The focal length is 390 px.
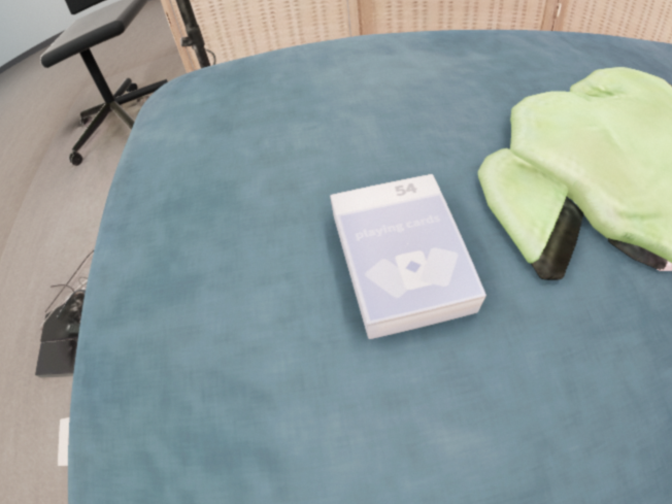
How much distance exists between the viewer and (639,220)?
0.174 meters

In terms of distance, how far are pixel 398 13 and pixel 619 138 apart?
2.529 ft

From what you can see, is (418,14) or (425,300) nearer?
(425,300)

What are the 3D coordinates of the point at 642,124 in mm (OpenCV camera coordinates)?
(219, -94, 206)

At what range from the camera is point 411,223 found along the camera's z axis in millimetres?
183

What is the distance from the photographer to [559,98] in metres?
0.230

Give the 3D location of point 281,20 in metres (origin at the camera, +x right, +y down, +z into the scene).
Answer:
(-0.137, -0.566, 0.823)

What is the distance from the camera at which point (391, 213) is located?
18.8cm

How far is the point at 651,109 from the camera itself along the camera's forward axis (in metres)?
0.215

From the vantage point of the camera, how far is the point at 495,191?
0.202m

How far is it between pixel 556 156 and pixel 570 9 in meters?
0.862

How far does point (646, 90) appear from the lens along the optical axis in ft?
0.760

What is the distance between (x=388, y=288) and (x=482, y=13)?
89.9 centimetres

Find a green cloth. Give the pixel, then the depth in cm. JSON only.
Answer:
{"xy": [633, 199], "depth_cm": 18.0}

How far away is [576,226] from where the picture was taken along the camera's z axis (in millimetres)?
187

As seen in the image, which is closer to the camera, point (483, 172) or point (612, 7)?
point (483, 172)

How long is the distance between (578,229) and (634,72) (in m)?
0.215

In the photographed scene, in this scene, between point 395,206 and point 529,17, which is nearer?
point 395,206
